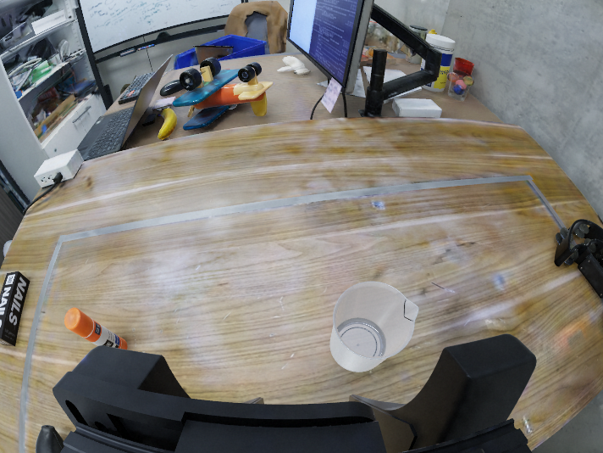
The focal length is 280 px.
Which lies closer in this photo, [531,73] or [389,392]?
[389,392]

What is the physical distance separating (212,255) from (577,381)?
0.608m

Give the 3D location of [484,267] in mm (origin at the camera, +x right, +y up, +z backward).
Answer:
(285, -63, -368)

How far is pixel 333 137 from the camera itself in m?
0.582

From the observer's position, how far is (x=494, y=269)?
36.5 centimetres

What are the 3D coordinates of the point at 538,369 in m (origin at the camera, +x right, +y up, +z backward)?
(0.334, -0.201, -0.256)

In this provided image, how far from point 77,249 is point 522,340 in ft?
2.464

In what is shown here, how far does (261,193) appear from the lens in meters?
0.472

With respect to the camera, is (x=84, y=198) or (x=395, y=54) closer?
(x=84, y=198)

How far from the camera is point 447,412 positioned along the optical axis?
42mm

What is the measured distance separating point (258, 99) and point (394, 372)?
2.194 feet

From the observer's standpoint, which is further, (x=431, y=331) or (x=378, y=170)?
(x=378, y=170)

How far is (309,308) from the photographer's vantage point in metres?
0.342

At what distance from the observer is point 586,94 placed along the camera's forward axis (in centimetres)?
40.1

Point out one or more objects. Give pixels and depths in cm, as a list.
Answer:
- clear measuring cup [362, 337]: 31.2 cm
- black laptop [106, 129]: 72.1 cm
- black box [5, 317]: 26.5 cm
- toy airplane [204, 92]: 65.0 cm
- white power outlet box [73, 158]: 52.9 cm
- black tambourine [598, 251]: 34.2 cm

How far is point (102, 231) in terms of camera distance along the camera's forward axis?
1.402 ft

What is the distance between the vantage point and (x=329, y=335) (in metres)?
0.318

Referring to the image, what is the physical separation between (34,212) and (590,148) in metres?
1.448
